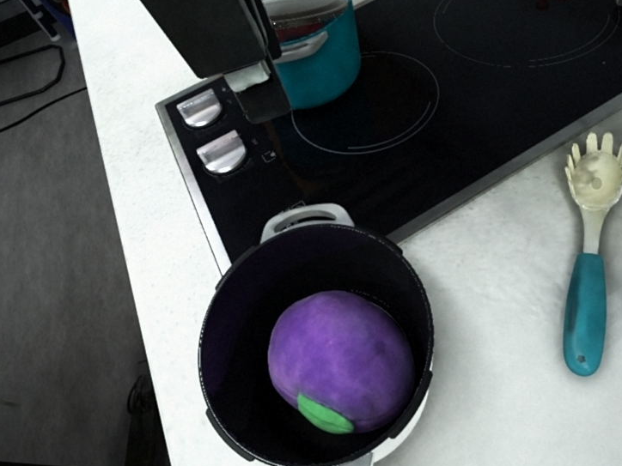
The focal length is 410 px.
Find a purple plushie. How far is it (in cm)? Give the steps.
Position in the image: (351, 390)
Endpoints: (283, 311), (401, 412)
Span in the image = √((401 - 283)² + (412 - 311)²) = 155 px
Real span ≈ 7.9 cm
Depth = focal length · real span / span in the image = 410 · 7.9 / 155 = 20.9 cm
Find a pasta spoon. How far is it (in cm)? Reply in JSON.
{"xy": [583, 300], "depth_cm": 24.0}
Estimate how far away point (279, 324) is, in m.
0.23
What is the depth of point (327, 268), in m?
0.26
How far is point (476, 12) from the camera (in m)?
0.44
